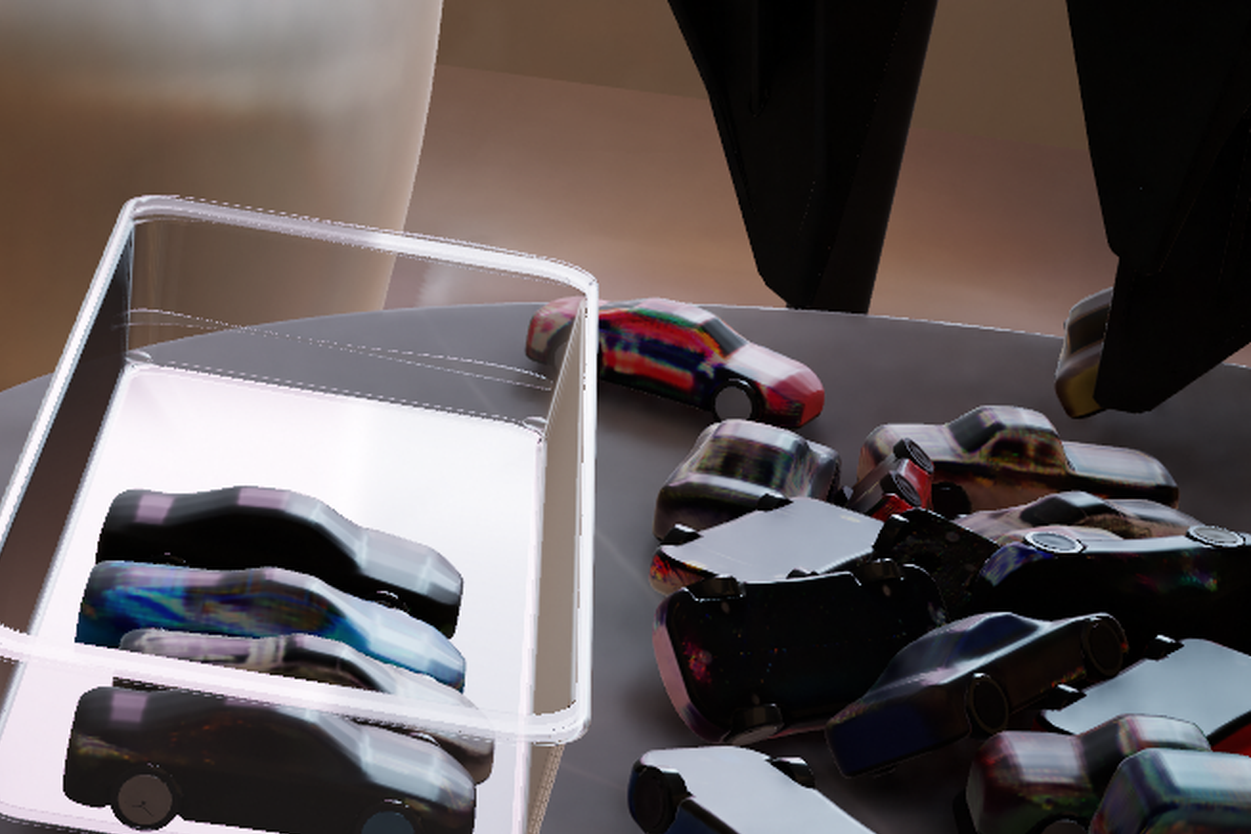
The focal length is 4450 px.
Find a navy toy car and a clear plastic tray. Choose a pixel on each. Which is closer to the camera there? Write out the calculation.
Navy toy car: pixel (919, 712), depth ≈ 77.9 cm
Clear plastic tray: pixel (461, 446), depth ≈ 93.9 cm
Depths: 77.9 < 93.9
Closer: navy toy car
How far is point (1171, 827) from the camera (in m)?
0.720
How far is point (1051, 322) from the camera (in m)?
2.607
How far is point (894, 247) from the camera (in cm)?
270.9
